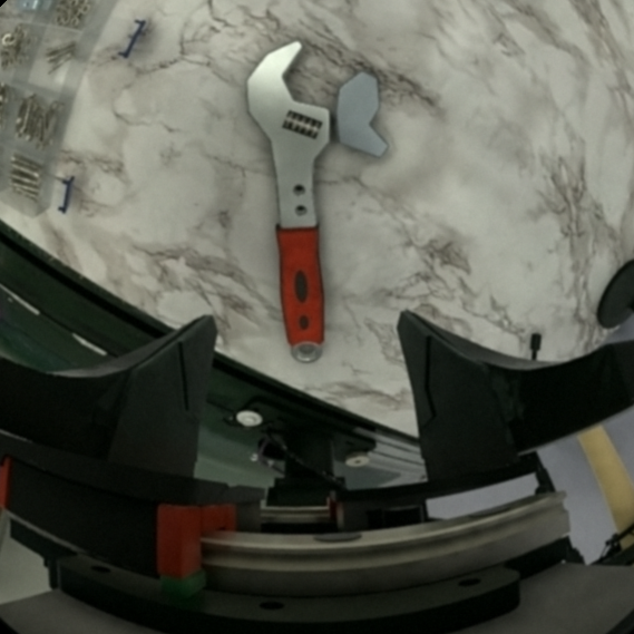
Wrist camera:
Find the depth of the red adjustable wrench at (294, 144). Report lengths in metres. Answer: 0.165 metres.
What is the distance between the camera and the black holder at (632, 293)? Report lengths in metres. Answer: 0.237 metres.
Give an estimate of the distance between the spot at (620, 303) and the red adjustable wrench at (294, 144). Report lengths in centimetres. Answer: 41.1 centimetres.
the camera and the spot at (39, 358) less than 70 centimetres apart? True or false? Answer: True.
